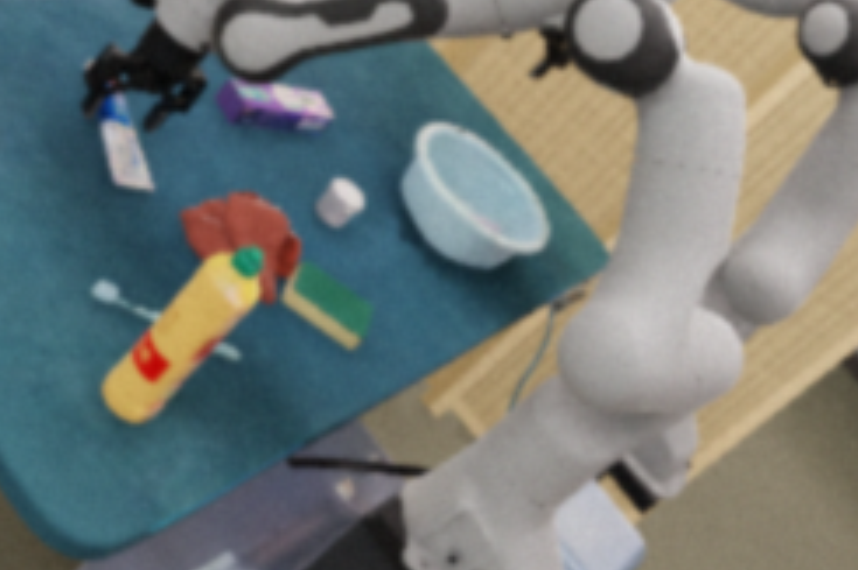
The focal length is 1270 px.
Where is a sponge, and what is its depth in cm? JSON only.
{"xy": [320, 291], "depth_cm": 157.5}
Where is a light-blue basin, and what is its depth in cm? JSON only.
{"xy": [439, 204], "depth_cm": 186.0}
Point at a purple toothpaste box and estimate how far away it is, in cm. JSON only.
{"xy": [299, 106], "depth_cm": 185.0}
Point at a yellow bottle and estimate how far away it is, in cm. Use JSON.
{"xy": [222, 291], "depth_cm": 117.2}
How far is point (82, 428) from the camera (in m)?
1.210
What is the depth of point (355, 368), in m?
1.560
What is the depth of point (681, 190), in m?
1.240
